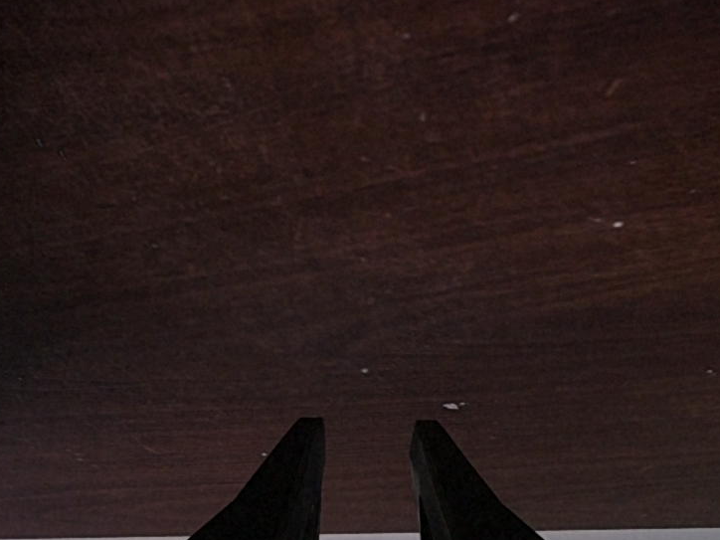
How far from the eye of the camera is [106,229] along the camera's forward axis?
238 mm

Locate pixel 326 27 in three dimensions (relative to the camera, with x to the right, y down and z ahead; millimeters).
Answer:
(-10, -74, 168)

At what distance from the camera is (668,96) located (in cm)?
17.2

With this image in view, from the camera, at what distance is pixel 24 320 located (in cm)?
29.1

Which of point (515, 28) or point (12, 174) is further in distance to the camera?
point (12, 174)

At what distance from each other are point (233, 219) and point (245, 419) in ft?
0.523

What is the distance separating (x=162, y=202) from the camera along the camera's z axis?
22.4cm

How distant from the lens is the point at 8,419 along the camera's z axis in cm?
37.0

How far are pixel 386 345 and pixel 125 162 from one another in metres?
0.143

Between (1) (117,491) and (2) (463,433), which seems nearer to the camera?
(2) (463,433)

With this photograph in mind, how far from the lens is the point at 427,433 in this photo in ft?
0.356

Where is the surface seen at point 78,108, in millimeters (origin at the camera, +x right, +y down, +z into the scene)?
(-101, -57, 198)

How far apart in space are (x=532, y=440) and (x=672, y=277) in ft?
0.459

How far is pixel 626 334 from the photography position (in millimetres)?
250

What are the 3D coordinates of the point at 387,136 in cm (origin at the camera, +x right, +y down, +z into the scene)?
(1.0, -4.7, 19.2)

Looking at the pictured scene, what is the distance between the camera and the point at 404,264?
23.4 centimetres

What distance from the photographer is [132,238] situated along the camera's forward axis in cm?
24.0

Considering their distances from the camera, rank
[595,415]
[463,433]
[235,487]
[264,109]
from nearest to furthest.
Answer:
1. [264,109]
2. [595,415]
3. [463,433]
4. [235,487]

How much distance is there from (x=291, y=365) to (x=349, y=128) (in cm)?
14.7

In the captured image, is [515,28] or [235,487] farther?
[235,487]

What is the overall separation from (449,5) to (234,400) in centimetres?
24.6

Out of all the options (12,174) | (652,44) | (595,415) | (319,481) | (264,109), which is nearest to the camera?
(319,481)
